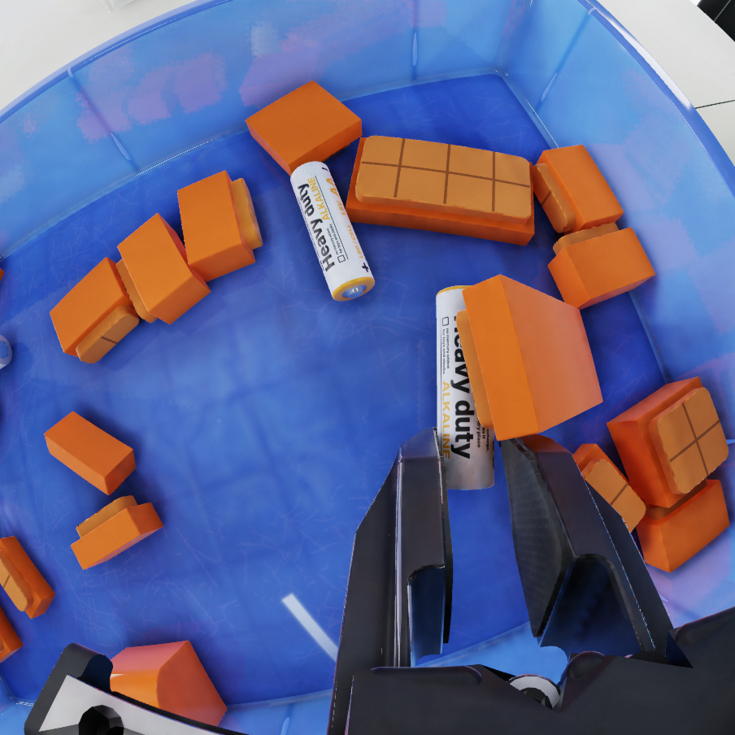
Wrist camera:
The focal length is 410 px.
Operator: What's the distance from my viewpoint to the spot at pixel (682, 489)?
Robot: 3.8 inches.
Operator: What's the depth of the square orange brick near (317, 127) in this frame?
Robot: 5.1 inches.
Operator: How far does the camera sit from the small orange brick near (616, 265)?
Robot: 4.6 inches.
